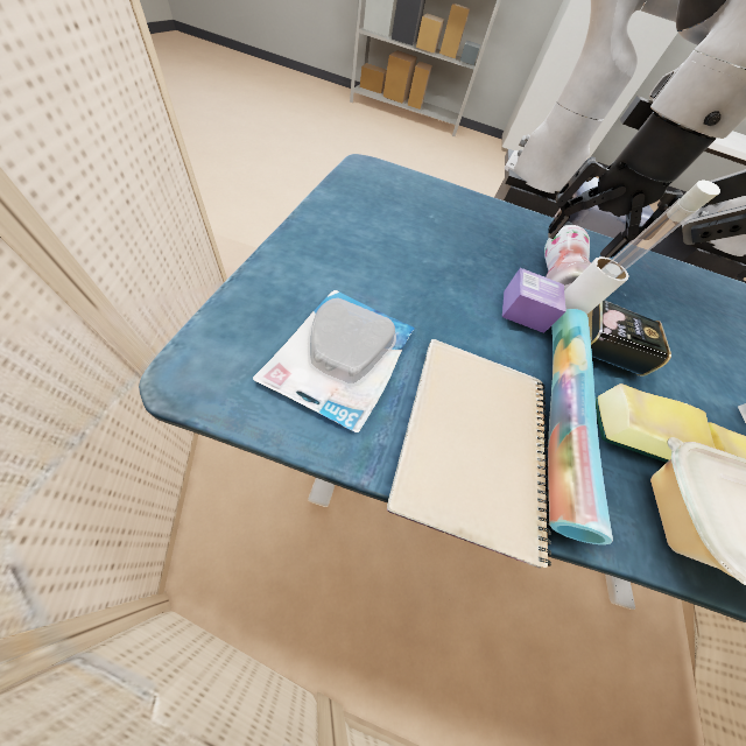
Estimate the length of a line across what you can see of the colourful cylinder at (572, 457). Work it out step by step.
Physical size: about 27.9 cm
Opposite edges: (557, 319), (582, 541)
Size in the image = sqrt((582 - 557)^2 + (541 - 319)^2) = 223 px
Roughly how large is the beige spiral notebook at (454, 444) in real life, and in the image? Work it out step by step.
Physical size: about 15.4 cm
Opposite edges: (405, 432), (547, 469)
Size in the image = sqrt((547 - 405)^2 + (469 - 432)^2) = 147 px
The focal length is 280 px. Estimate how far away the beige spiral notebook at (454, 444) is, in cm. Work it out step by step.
Distance = focal length * physical size / size in the image = 280 * 15.4 / 147 = 29.3 cm
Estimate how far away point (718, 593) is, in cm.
26.6
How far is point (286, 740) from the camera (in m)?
0.470
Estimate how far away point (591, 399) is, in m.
0.312
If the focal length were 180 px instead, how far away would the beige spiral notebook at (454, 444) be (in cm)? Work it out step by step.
Distance = focal length * physical size / size in the image = 180 * 15.4 / 147 = 18.9 cm
